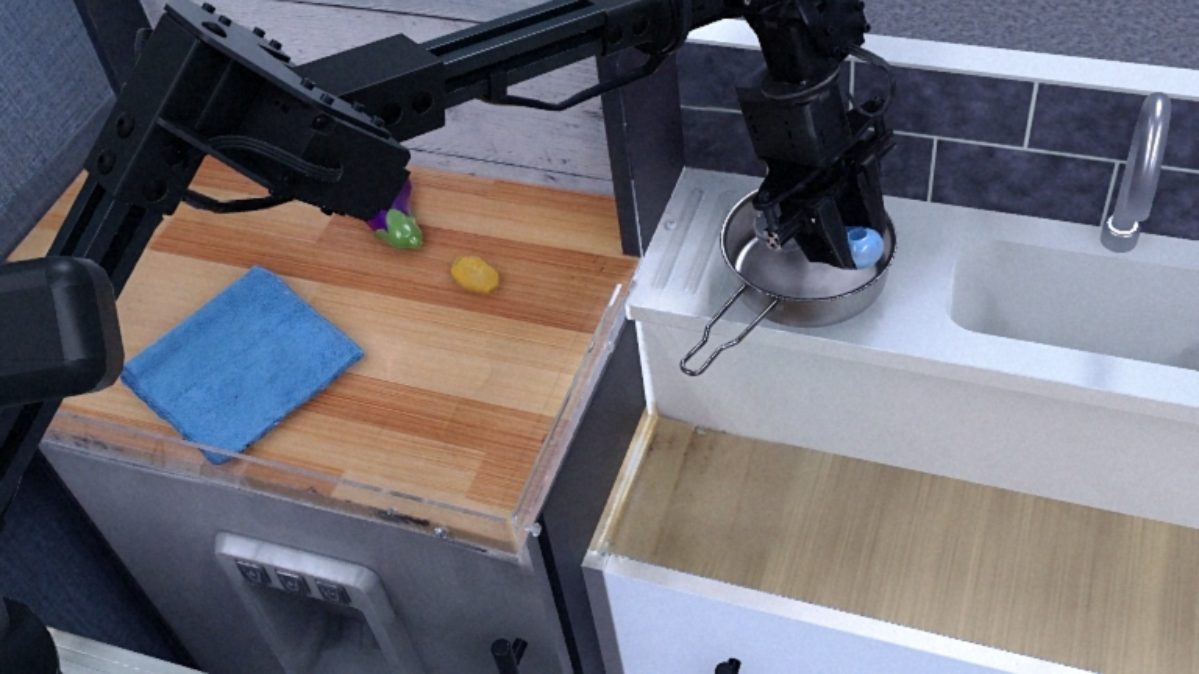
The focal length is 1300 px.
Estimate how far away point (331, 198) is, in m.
0.435
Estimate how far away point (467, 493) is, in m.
0.667
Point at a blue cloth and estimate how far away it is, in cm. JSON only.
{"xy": [250, 347], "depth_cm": 74.5}
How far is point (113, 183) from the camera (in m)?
0.425
